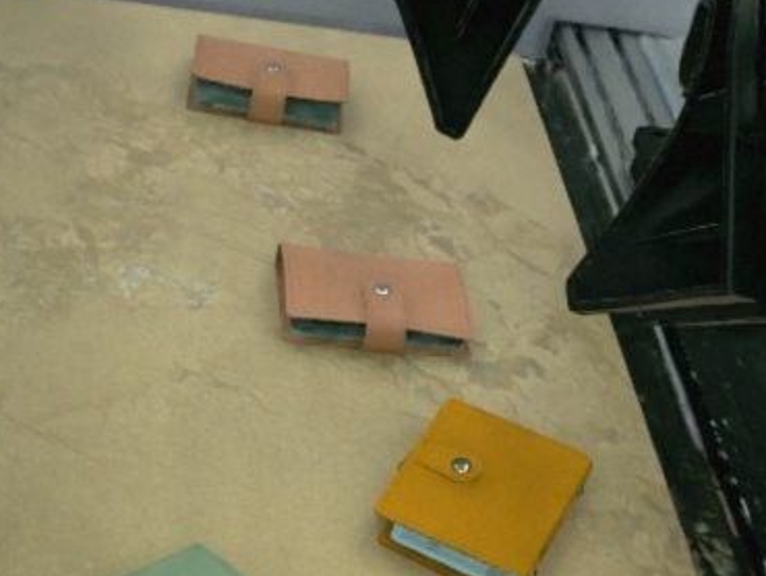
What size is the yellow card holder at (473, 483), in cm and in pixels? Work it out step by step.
Actual span ≈ 8.2 cm
Edge pixels: (403, 459), (556, 536)
Apparent span = √((556 − 403)² + (536 − 459)²) = 171 px
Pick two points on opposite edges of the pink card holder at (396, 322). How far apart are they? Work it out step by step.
Actual span ≈ 11.1 cm
Edge pixels: (277, 291), (471, 314)
Apparent span = √((471 − 277)² + (314 − 291)²) = 195 px
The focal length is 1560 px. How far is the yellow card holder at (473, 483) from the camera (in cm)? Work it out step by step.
Depth = focal length × actual span / apparent span = 1560 × 8.2 / 171 = 74.8 cm
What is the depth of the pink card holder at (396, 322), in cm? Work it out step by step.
Depth = focal length × actual span / apparent span = 1560 × 11.1 / 195 = 88.8 cm
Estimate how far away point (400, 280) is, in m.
0.881
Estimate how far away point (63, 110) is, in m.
1.001
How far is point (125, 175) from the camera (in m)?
0.955
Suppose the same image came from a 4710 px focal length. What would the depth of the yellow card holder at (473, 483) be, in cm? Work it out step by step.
Depth = focal length × actual span / apparent span = 4710 × 8.2 / 171 = 225.9 cm
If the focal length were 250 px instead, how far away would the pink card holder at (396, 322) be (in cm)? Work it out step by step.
Depth = focal length × actual span / apparent span = 250 × 11.1 / 195 = 14.2 cm
